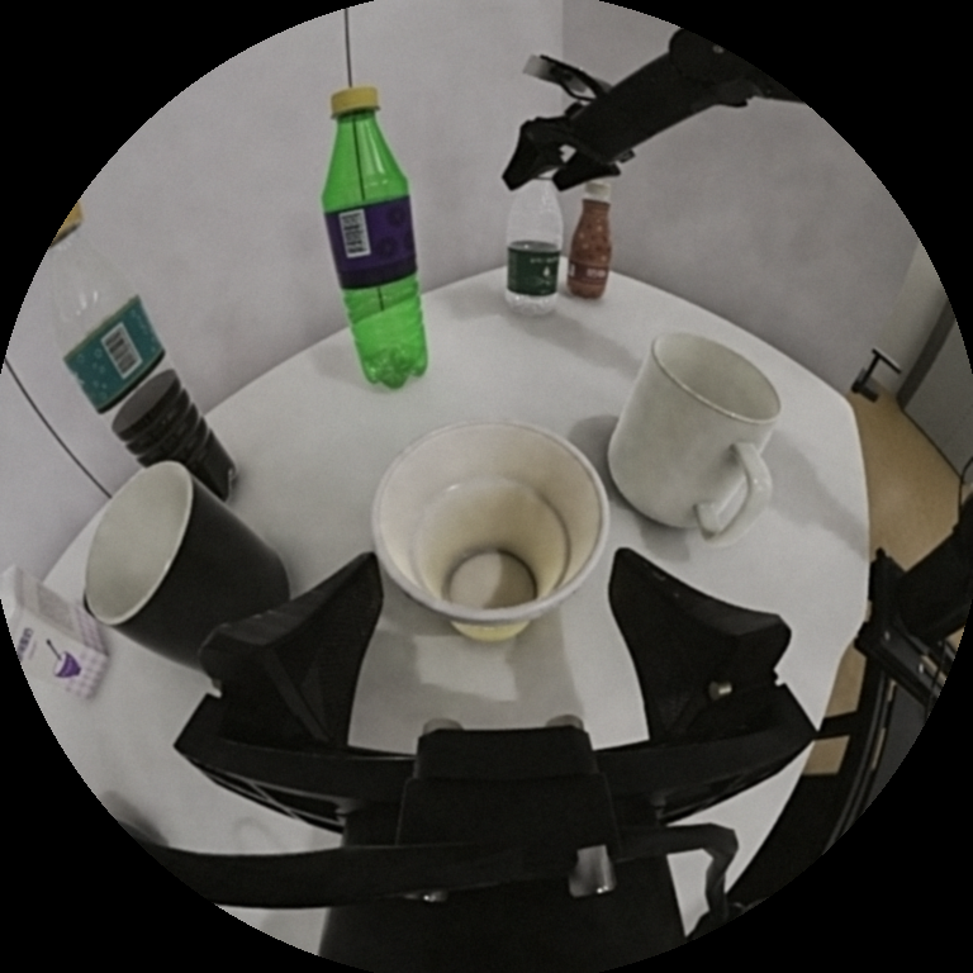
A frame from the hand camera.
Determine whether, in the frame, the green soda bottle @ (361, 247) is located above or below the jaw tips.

above

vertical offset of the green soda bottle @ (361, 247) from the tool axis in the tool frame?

0.156 metres up

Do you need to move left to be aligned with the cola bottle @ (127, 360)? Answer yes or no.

yes

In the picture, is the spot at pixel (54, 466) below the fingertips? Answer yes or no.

no

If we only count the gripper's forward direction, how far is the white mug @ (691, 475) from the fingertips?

0.045 metres

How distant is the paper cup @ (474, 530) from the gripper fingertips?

0.044 metres

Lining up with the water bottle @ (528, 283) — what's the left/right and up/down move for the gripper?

0.042 metres to the right / 0.165 metres up

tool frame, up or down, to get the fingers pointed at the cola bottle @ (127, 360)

up

